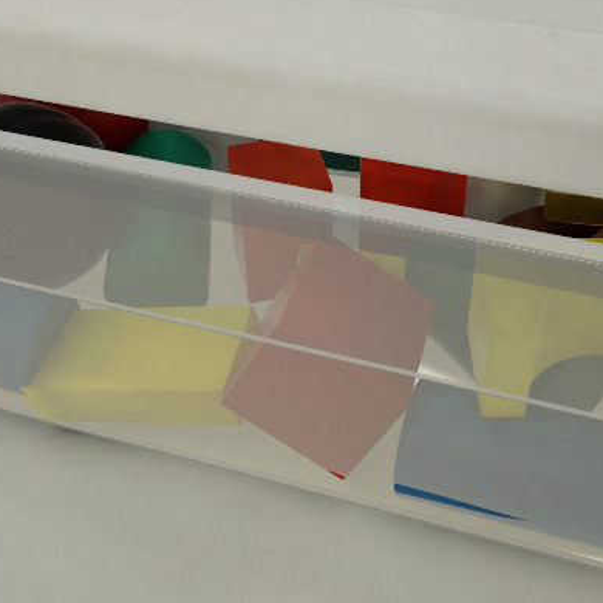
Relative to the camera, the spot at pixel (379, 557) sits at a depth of 0.28 metres.
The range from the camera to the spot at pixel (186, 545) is 0.28 metres.
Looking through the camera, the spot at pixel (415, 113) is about 0.15 metres away.
